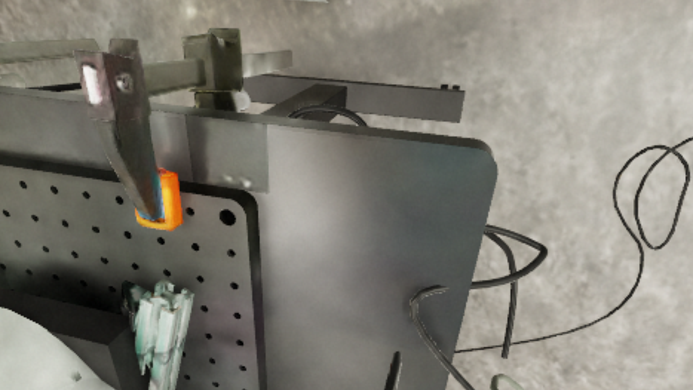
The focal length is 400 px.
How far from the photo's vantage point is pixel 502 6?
3.025ft

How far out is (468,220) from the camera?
0.732 feet

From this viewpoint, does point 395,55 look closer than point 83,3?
Yes

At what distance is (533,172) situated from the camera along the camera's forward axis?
40.62 inches

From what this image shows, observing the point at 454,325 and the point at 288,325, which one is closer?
the point at 454,325

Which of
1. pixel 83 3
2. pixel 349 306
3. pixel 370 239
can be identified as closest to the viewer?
pixel 370 239

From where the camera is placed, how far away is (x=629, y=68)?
90.7 cm

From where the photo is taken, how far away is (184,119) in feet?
0.80

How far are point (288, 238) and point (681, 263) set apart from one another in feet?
3.92

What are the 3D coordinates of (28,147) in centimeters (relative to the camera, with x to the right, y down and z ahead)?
(-22.4, -3.2, 28.3)

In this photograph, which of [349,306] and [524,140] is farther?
[524,140]

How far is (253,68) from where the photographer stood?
34.3 centimetres

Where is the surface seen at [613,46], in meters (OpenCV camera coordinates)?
(0.574, -0.314, 0.900)

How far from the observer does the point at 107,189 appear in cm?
25.6

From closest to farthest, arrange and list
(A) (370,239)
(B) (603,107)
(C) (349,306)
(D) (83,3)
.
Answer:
(A) (370,239), (C) (349,306), (B) (603,107), (D) (83,3)

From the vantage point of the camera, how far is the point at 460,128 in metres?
1.03

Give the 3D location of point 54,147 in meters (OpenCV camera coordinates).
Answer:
(-0.202, -0.031, 0.278)

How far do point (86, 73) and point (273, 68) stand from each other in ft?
0.67

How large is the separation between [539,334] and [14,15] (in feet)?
6.00

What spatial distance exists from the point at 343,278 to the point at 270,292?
5.7 cm

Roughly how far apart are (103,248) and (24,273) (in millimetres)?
92

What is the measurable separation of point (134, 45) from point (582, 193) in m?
1.08

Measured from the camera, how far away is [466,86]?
3.269 feet
